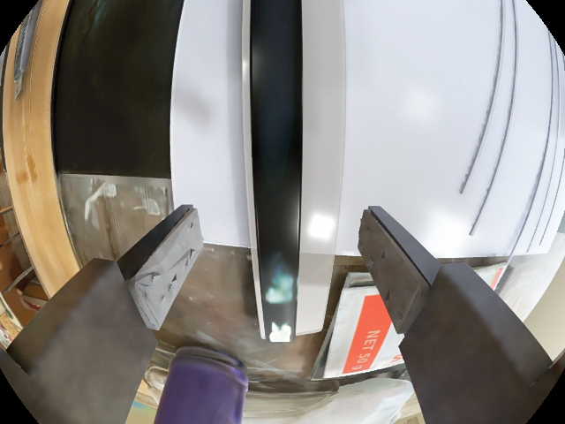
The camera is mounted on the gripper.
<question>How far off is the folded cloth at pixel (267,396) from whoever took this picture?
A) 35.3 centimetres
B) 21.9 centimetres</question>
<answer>B</answer>
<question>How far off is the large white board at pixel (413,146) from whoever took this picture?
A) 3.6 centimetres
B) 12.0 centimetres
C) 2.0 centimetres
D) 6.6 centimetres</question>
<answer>B</answer>
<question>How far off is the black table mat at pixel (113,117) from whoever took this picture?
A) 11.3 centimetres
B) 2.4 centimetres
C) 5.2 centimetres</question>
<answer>A</answer>
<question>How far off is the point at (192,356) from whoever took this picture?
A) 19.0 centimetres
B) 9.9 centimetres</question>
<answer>A</answer>
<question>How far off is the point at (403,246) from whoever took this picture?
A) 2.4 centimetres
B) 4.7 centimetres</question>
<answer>B</answer>
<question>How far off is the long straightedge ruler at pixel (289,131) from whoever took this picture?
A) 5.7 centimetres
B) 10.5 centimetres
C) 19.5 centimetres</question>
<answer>B</answer>
